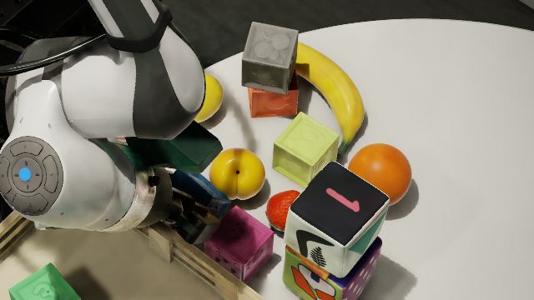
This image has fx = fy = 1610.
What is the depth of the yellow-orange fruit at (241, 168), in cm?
179.9
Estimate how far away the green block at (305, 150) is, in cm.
191.7
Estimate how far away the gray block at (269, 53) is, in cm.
188.7
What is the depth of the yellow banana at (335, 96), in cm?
196.1
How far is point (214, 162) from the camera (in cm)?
178.3
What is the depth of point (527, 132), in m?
1.875
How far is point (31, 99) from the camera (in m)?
1.467
